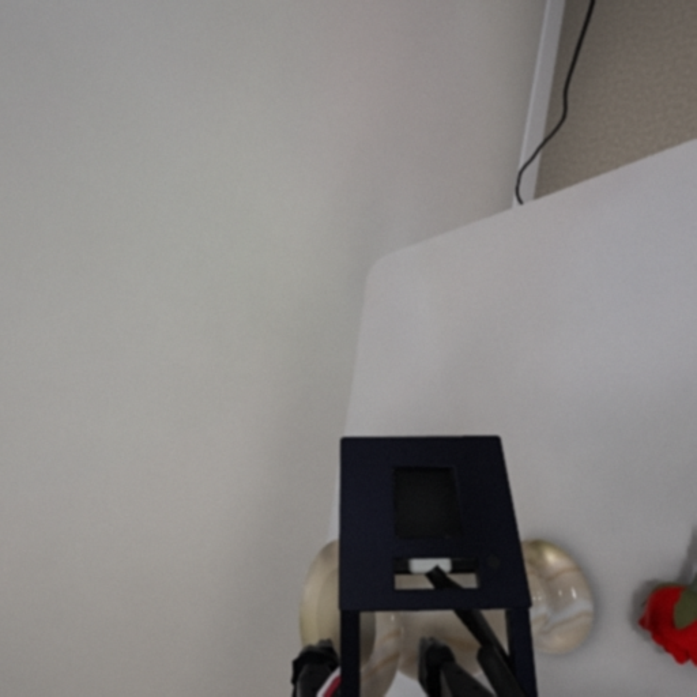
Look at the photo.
- Say whether the spot at pixel [402, 413] is less than 73 cm from the pincer tips.
- Yes
- Say whether the spot at pixel [421, 304] is less than 70 cm from the pincer tips.
- Yes
- Say whether the spot at pixel [665, 341] is less than 16 cm from the pincer tips.
- No
